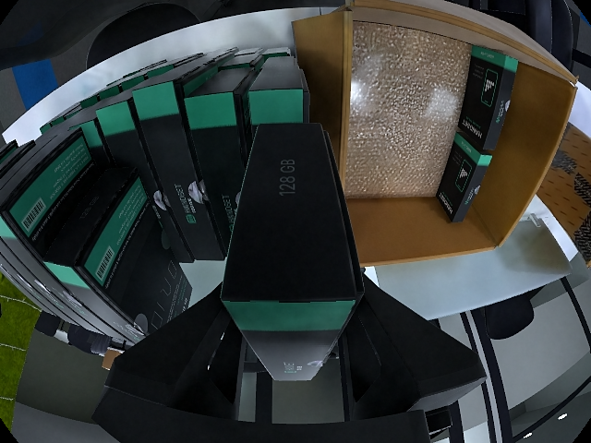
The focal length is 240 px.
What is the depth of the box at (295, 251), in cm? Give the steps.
True size ≈ 4.0 cm
Edge pixels: (228, 251), (357, 251)
Apparent size = 357 − 228 = 129 px
Distance = focal length × true size / apparent size = 240 × 4.0 / 129 = 7.4 cm
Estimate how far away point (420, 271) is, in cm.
59.3
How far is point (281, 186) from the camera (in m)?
0.09
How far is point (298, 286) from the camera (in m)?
0.06
